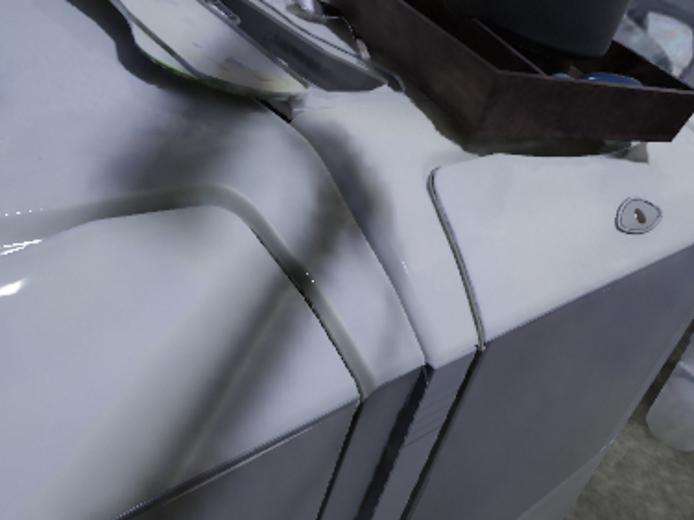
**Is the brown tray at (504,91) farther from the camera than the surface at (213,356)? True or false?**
true

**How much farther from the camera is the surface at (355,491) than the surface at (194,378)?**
by 153 mm

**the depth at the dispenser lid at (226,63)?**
That's 528 mm.

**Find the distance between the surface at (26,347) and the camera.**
327 mm or so.

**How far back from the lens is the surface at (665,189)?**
It's about 755 mm away.

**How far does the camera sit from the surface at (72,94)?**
Maybe 453 mm.

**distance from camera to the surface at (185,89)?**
Its depth is about 505 mm.

